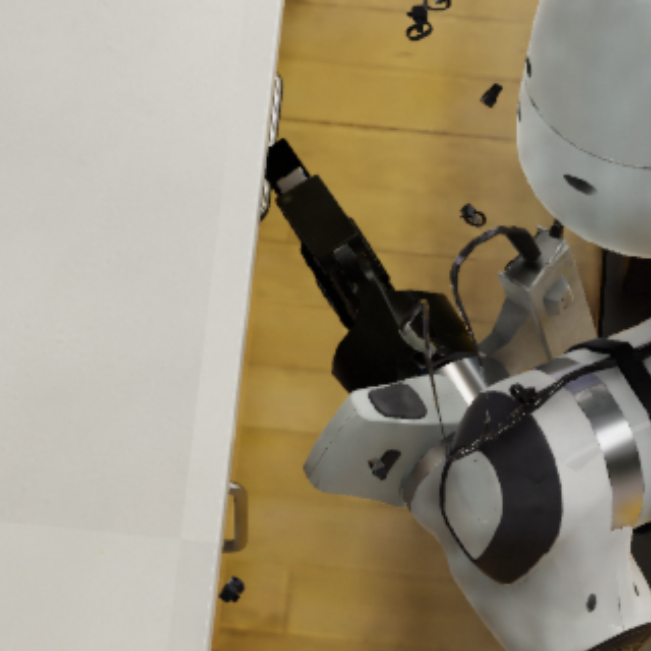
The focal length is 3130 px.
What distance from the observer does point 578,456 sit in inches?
61.37

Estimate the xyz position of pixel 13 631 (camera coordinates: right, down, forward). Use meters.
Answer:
(-0.157, 0.153, 1.569)

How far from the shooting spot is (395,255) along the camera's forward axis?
261.5 cm

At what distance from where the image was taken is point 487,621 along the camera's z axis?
5.436 feet

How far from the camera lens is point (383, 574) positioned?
2495 millimetres

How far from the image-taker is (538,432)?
5.112 ft

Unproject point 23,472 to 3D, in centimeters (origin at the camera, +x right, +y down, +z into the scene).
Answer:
(-15.5, 7.6, 160.5)

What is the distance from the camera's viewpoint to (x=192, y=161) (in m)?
1.683

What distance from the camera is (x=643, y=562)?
2.387 meters

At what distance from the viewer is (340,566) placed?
2.497 metres

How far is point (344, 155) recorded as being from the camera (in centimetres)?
265.3
